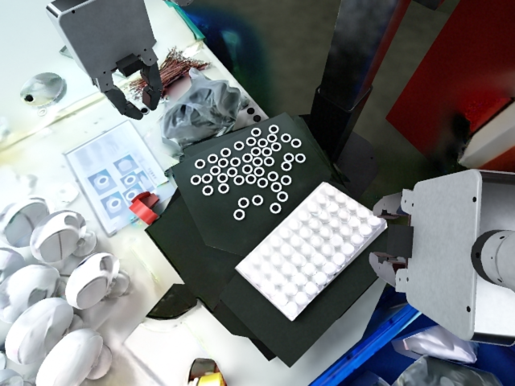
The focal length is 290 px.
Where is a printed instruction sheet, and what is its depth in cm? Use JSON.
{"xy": [121, 165], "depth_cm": 84.7}
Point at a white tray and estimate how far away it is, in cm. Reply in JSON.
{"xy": [300, 268], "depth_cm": 61.3}
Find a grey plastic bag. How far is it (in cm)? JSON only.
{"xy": [188, 126], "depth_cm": 80.1}
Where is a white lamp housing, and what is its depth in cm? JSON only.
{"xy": [84, 363], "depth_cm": 61.1}
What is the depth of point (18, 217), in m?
0.674
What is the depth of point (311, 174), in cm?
75.2
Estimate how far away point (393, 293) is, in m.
0.907
